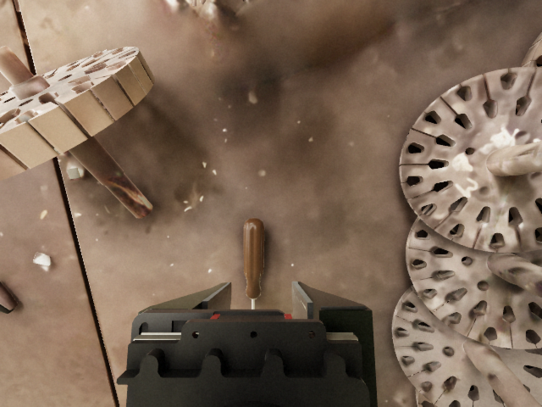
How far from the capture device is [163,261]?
0.24 m

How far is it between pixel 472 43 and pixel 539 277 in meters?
0.17

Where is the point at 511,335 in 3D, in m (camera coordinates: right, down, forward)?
(0.181, 0.099, 0.193)

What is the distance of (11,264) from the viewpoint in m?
0.24

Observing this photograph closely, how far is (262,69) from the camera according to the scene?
7.89 inches

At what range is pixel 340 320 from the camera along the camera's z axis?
105 millimetres

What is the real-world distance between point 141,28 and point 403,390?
0.41m

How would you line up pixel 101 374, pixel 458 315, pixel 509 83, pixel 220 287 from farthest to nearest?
pixel 101 374, pixel 458 315, pixel 509 83, pixel 220 287

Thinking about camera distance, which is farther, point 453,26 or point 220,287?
point 453,26

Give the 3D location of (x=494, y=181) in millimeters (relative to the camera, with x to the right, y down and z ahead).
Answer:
(158, -15, 181)

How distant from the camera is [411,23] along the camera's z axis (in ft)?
0.63

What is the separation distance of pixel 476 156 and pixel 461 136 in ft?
0.06

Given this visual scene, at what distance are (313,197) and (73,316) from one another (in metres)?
0.26

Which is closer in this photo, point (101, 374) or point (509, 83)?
point (509, 83)

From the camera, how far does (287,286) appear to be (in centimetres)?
24.3

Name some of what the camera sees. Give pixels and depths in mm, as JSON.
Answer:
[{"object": "slotted disc", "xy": [71, 126], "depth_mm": 114}]

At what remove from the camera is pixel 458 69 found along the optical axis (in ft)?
0.66

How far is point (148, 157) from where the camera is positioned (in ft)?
0.71
